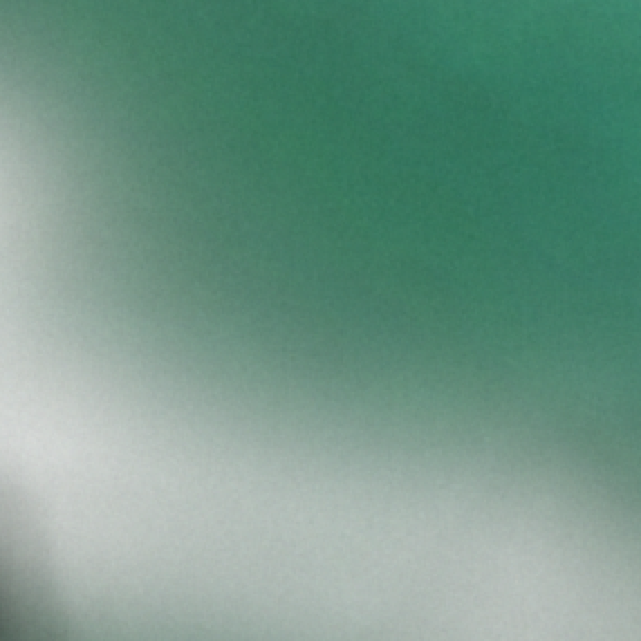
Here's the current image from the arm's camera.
how far the surface at (144,458) from the surface at (550,382)
In centimeters, please. No need to be exact. Just the number. Answer: 4
How far off is the surface at (171,124) from whoever took this picture in centimeters? No need to be exact. Just the number. Answer: 12
Give the depth of the surface at (377,34) relative to the camera. In centimeters, please. No need to be exact. Just the number. Answer: 13
camera to the surface at (227,45) distance pls
In centimeters, please. No need to be exact. Just the number. Answer: 12
Depth reading at the surface at (144,458) in centimeters? No need to be exact. Just the number. Answer: 12
For this image, determine the depth of the surface at (601,417). In centimeters, please. No need to be exact. Just the number. Answer: 12
If I'm looking through this camera, how far away is the surface at (160,393) in centimeters? No need to be exact. Just the number. Answer: 12
How far back from the lens is the surface at (550,382) in centimeters? No need to be exact. Just the number. Answer: 12
